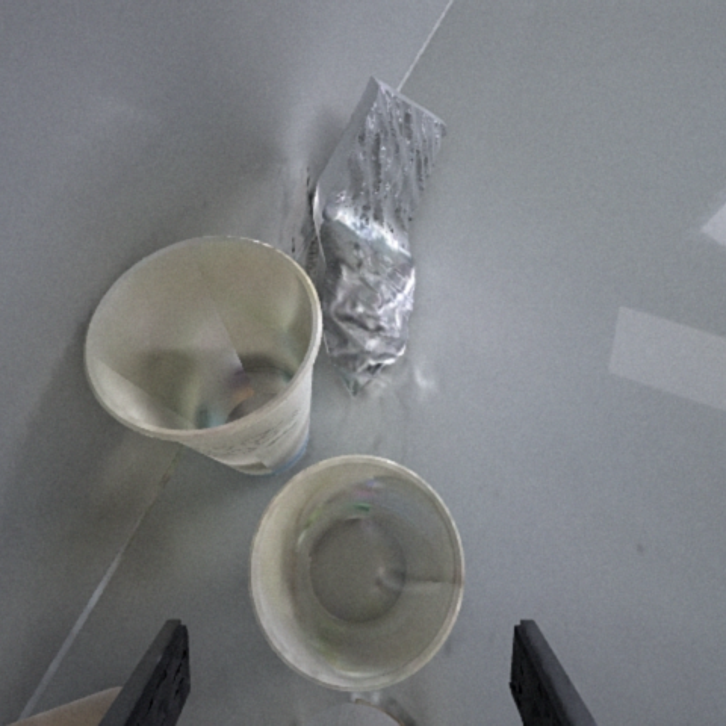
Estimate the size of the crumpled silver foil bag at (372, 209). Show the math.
Physical span ≈ 19.5 cm
Edge pixels: (340, 376), (395, 91)
Span in the image = √((395 − 340)² + (376 − 91)²) = 290 px
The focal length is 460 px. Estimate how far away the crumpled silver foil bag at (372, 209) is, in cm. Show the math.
Distance from the camera = focal length × physical span ÷ span in the image = 460 × 19.5 ÷ 290 = 30.9 cm
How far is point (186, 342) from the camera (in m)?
0.235
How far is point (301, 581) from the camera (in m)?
0.238
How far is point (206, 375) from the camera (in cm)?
26.1
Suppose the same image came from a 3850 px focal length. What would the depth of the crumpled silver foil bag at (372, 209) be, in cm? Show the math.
Distance from the camera = focal length × physical span ÷ span in the image = 3850 × 19.5 ÷ 290 = 258.9 cm
